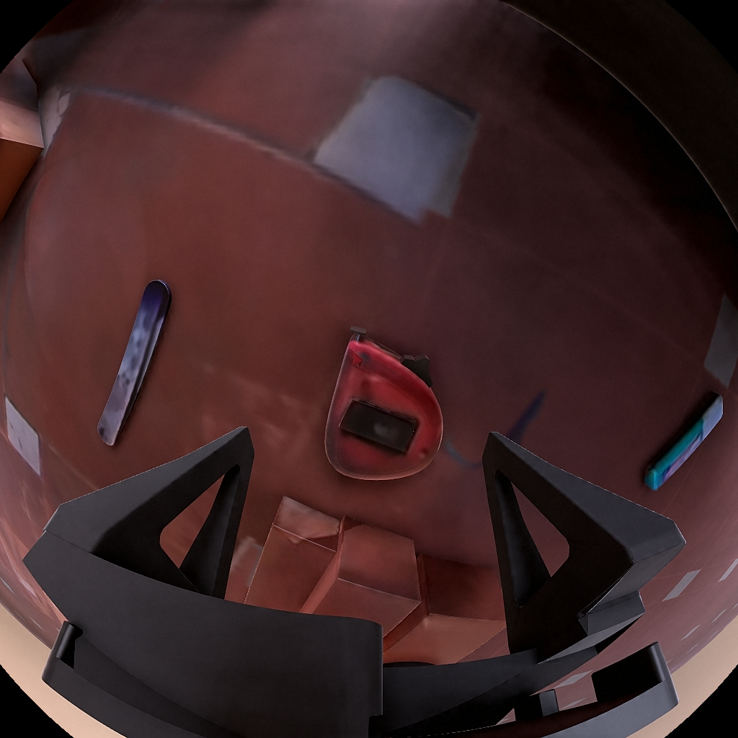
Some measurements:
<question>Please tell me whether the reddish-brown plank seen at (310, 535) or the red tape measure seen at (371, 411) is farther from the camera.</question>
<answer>reddish-brown plank</answer>
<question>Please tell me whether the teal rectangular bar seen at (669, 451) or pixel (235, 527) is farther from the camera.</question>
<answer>teal rectangular bar seen at (669, 451)</answer>
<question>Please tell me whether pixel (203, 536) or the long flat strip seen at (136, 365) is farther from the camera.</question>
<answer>long flat strip seen at (136, 365)</answer>
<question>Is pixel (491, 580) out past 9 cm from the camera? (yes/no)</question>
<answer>yes</answer>
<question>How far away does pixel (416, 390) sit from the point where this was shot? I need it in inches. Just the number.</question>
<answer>5.7</answer>
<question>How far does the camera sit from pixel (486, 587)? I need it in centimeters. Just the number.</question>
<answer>19.2</answer>
